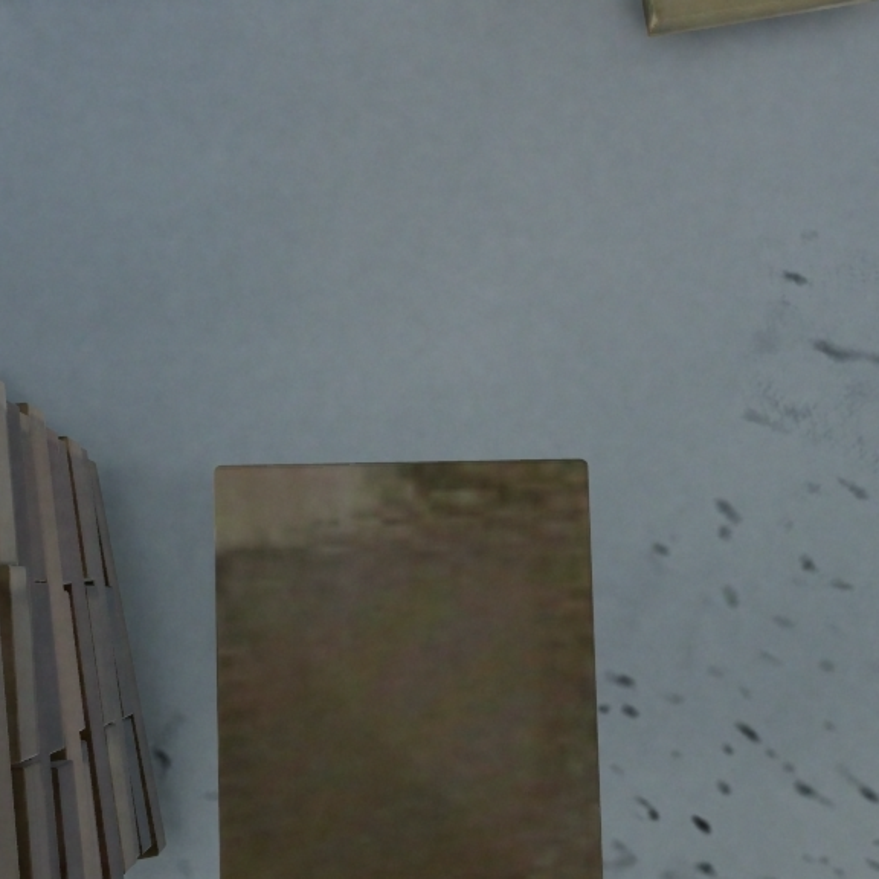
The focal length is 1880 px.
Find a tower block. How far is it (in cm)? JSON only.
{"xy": [9, 606], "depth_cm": 21.2}
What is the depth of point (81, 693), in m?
0.274
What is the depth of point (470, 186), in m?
0.347
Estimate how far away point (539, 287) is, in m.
0.346
